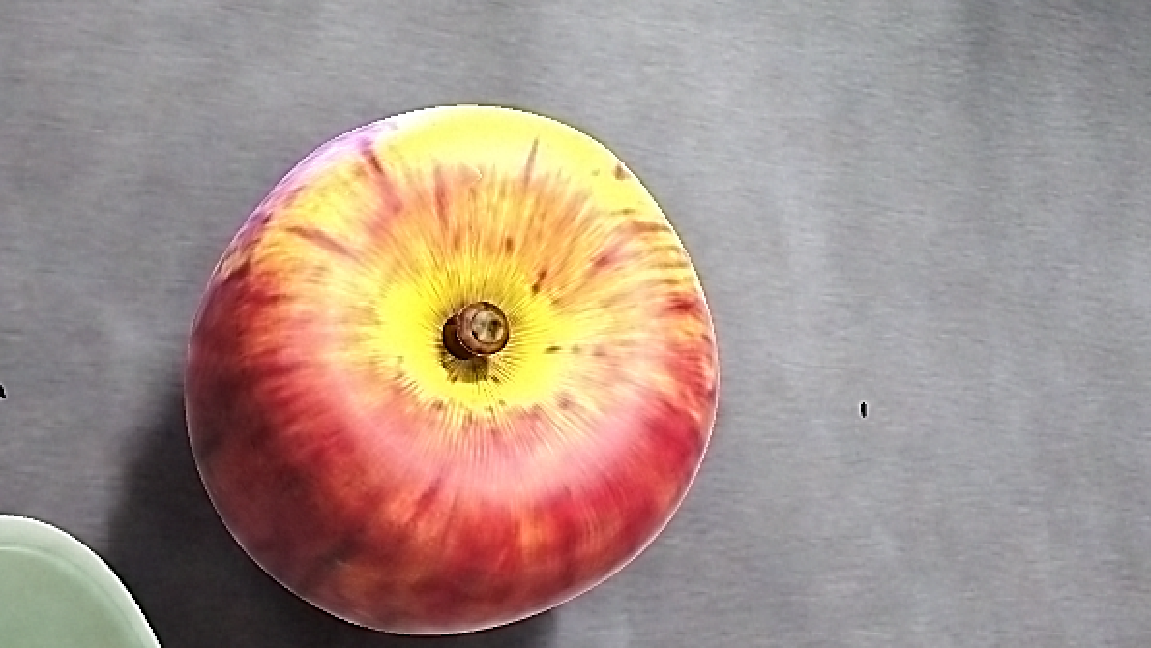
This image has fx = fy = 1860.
Input: The red apple near (393, 308) less wide than 0.03 m? (Y/N)
Output: N
